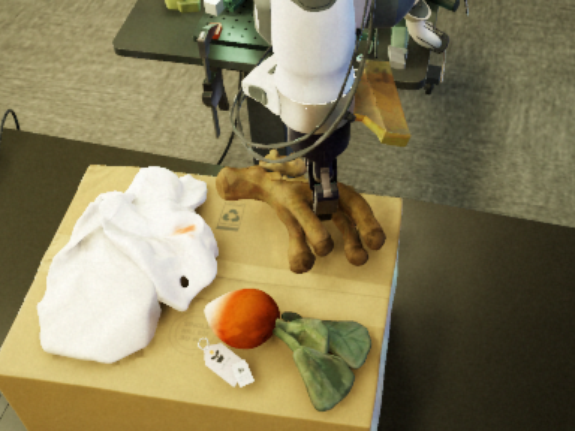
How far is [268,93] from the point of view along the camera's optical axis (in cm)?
87.1

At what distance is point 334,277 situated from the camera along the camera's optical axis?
99.8 cm

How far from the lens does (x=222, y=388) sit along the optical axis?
90.3cm

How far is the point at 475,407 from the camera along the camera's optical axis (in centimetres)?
115.1

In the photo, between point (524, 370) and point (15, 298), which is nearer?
point (524, 370)

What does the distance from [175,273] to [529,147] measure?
1.84 metres

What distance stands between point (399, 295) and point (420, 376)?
0.15 m

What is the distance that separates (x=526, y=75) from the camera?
2.77 m

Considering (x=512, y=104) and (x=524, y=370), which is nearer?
(x=524, y=370)

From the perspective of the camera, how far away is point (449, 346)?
1222mm

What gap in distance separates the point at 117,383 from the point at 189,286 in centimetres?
14.5

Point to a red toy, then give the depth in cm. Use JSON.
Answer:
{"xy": [246, 325], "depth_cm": 87.5}

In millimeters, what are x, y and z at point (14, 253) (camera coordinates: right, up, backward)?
(-481, -67, -1390)

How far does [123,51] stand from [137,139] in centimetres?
114.0

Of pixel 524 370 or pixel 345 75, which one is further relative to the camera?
pixel 524 370

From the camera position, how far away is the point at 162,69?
2.88 metres

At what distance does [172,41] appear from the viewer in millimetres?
1522

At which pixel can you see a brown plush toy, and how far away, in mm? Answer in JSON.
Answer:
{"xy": [291, 196], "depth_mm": 984}

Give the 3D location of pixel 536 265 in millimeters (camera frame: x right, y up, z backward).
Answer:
(428, -86, -1317)
